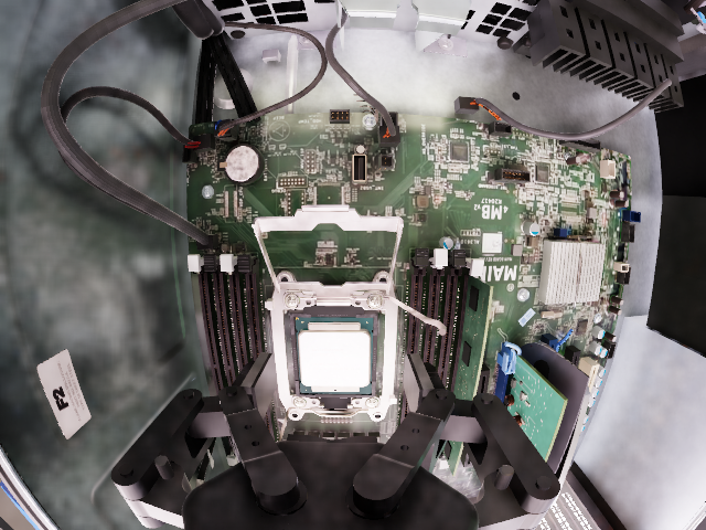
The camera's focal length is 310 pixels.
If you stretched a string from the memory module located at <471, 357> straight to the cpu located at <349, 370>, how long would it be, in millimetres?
72 millimetres
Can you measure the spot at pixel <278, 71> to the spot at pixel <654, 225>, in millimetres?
323 millimetres
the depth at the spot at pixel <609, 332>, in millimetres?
181 millimetres
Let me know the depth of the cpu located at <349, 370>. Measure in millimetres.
177 millimetres
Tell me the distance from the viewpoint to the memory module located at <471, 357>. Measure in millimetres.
160 millimetres
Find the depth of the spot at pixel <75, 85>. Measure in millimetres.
68 millimetres
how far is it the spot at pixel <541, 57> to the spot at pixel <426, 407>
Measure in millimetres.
174 millimetres
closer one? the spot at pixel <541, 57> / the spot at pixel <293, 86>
the spot at pixel <541, 57>
